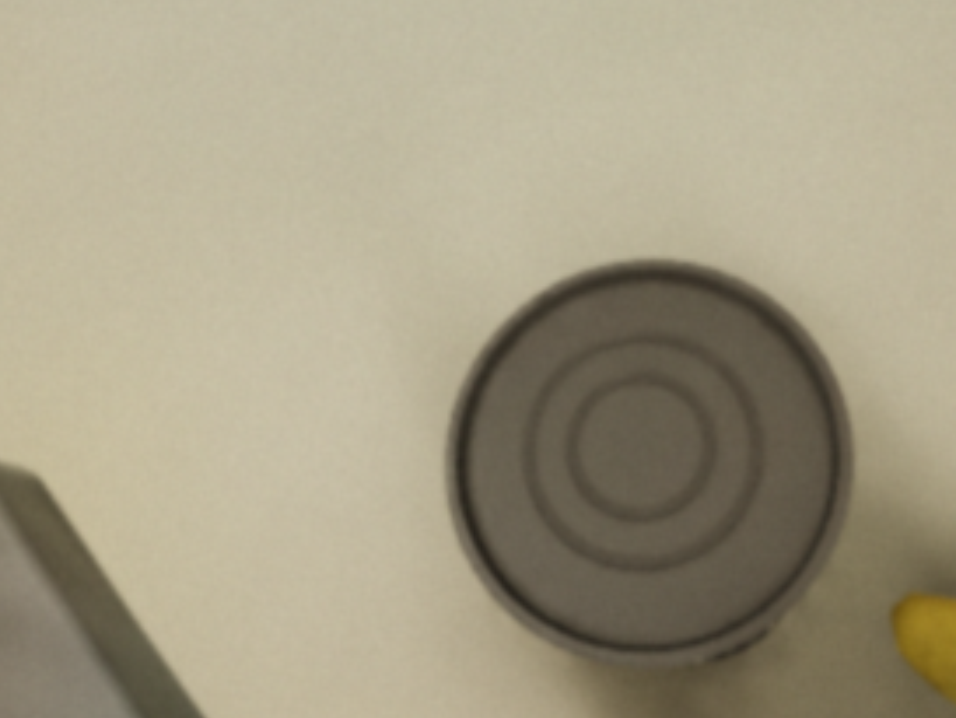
Query: Give me the width of the small can at (625, 478), please. Use cm.
Result: 4.3
